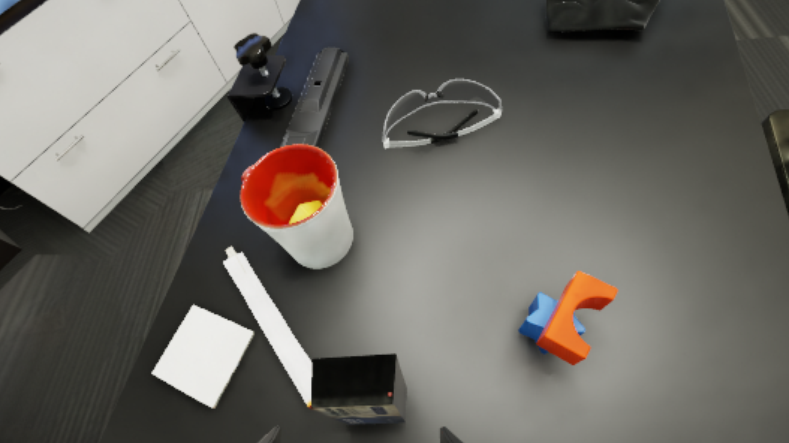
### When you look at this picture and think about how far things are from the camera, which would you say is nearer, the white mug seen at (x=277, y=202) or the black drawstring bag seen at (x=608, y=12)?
The white mug.

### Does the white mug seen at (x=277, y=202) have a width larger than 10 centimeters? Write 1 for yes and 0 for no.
0

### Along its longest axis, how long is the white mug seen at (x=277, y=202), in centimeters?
12.6 centimeters.

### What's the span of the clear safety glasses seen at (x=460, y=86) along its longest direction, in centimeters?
13.8 centimeters.

